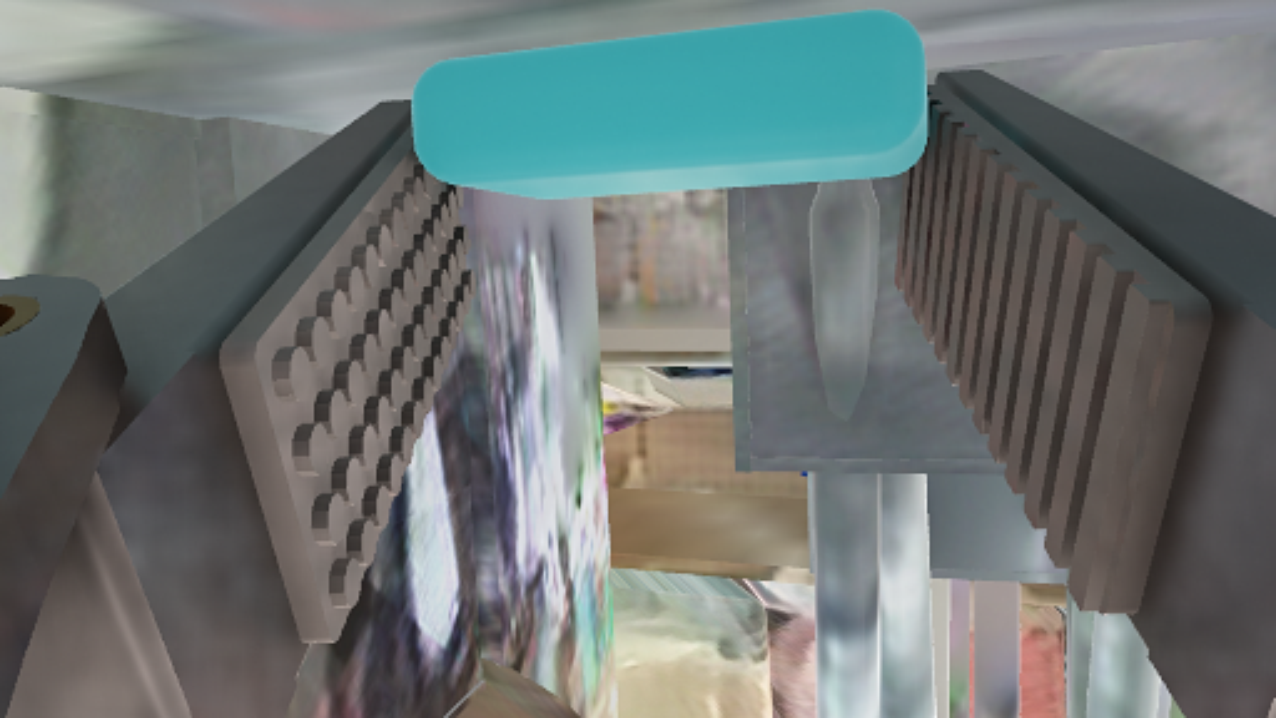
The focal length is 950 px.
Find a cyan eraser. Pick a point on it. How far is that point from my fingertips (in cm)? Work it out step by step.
Where the fingertips would meet: pixel (682, 196), depth ~ 10.3 cm
Cyan eraser: pixel (773, 125), depth ~ 7.3 cm
Ahead = object depth - fingertip depth = 7.3 - 10.3 = -3.0 cm
Right of the fingertips ~ 0.6 cm
Down from the fingertips ~ 0.0 cm
Total distance = sqrt(ahead**2 + right**2 + down**2) = sqrt((-3.0)**2 + 0.6**2 + 0.0**2) = 3.1 cm
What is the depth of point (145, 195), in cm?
14.4
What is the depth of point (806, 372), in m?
0.139
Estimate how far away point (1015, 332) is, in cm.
7.0
